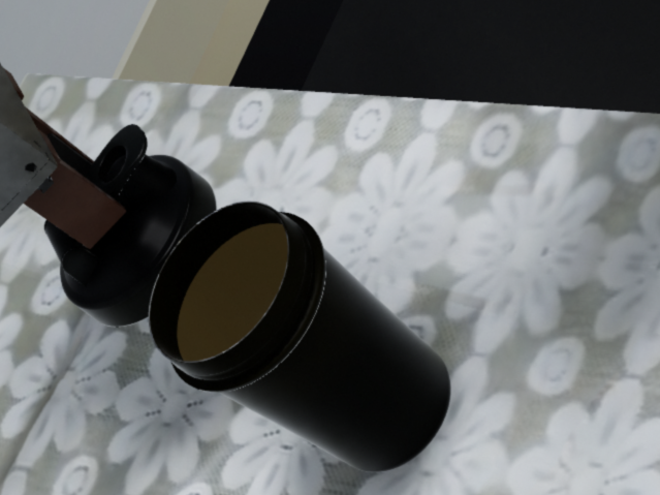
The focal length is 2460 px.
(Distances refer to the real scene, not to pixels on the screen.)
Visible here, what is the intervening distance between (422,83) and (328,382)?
48.5cm

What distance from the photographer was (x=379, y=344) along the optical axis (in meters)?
1.106

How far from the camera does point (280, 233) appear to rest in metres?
1.115

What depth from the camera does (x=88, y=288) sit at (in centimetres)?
122.9

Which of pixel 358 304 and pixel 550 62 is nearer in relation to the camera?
pixel 358 304

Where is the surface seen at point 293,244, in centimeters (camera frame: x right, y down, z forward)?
(-1.6, -0.1, 106.8)

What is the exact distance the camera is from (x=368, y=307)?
3.625 ft

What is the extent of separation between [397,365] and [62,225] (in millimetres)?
191

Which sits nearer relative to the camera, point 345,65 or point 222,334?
point 222,334

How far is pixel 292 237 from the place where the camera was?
1071mm

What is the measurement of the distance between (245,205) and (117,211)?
127 millimetres

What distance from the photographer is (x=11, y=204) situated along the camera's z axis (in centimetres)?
112.6

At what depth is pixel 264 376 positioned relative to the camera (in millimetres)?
1072

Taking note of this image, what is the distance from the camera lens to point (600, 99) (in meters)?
1.437

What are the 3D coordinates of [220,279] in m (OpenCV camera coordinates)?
(-0.050, 0.015, 1.132)

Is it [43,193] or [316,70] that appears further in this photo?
[316,70]

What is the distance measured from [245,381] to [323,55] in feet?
1.905

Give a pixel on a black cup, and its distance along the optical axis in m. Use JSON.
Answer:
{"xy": [367, 368], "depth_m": 1.100}
